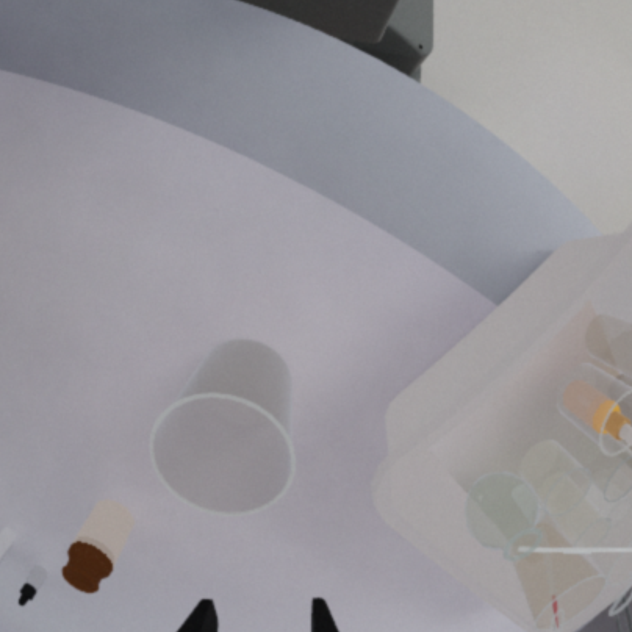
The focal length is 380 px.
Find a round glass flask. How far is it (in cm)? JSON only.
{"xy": [512, 518], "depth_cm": 22.8}
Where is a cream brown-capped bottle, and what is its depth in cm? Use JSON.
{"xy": [118, 526], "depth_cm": 27.8}
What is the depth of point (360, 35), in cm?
27.0
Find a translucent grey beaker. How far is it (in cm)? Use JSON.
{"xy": [243, 413], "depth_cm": 27.2}
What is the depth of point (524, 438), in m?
0.280
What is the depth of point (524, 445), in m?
0.282
